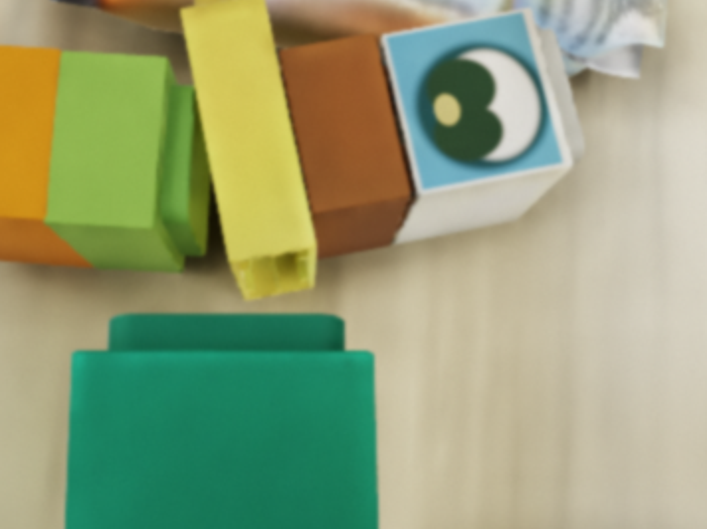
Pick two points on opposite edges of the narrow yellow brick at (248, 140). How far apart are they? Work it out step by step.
Real span ≈ 1.6 cm
Edges: (206, 149), (292, 132)
Span in pixels = sqrt((292 - 206)^2 + (149 - 132)^2) = 88 px
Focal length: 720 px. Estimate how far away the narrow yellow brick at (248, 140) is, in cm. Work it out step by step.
Distance = focal length * real span / span in pixels = 720 * 1.6 / 88 = 13.1 cm
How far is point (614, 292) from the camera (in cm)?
15.8
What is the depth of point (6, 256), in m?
0.154
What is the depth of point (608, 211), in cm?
16.1
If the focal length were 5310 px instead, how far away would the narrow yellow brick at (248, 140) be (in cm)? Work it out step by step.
Distance = focal length * real span / span in pixels = 5310 * 1.6 / 88 = 96.5 cm
